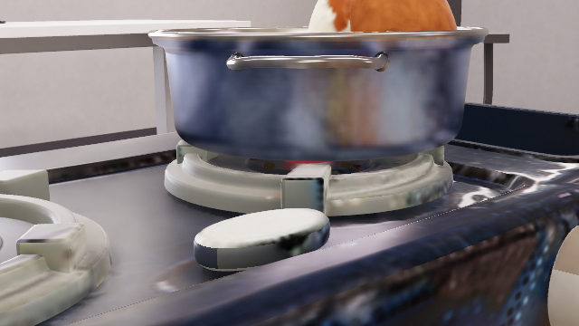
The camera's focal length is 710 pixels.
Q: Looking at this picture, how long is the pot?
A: 8.2 centimetres
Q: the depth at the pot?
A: 17.4 centimetres
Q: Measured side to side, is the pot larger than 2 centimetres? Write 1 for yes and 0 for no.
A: 1
